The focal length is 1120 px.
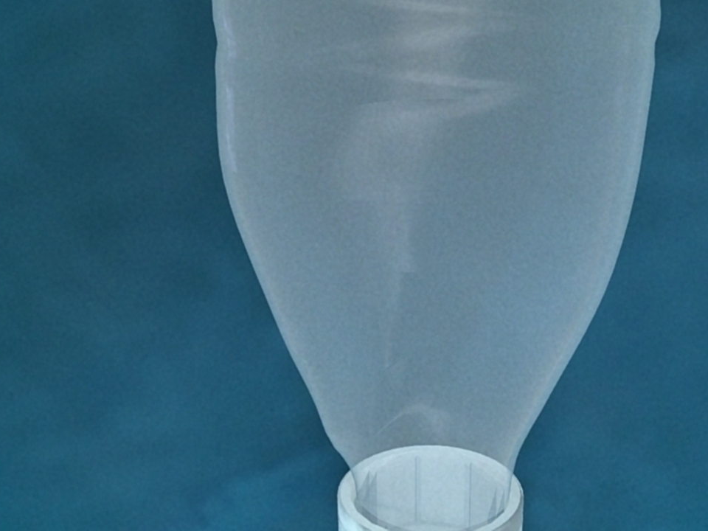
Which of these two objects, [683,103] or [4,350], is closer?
[683,103]

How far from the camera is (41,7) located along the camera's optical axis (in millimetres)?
198

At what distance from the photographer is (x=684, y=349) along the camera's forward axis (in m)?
0.218

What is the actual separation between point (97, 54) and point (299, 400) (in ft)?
0.252

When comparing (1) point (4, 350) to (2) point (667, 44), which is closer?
(2) point (667, 44)

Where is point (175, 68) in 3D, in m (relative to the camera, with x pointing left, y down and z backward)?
(0.032, -0.035, -0.201)

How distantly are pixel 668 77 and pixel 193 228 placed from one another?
91mm

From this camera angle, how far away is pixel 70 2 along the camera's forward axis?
197 millimetres

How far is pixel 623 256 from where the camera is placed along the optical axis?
21.1 cm

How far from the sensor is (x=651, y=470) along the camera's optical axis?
22.7 cm

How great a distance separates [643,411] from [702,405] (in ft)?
0.039

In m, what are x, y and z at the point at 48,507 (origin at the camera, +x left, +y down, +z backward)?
(0.063, 0.050, -0.234)

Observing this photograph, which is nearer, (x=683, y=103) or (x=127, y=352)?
(x=683, y=103)

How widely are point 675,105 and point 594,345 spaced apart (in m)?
0.049

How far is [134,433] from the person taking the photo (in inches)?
8.94

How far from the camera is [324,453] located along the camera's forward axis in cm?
22.8

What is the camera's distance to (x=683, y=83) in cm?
19.9

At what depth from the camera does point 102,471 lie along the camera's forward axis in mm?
230

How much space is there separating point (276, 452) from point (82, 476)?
1.58 inches

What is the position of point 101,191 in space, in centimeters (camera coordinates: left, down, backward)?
(4.7, -1.4, -20.9)

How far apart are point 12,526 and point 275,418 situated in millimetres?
61
